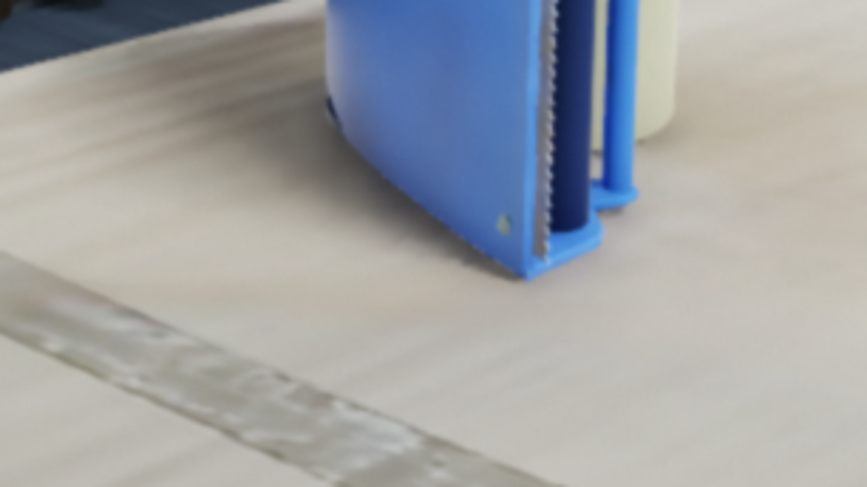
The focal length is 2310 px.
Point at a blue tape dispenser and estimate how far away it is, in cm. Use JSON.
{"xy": [559, 52], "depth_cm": 48.7}
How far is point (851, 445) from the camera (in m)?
0.412
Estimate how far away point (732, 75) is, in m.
0.627
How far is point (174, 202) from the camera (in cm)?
51.9
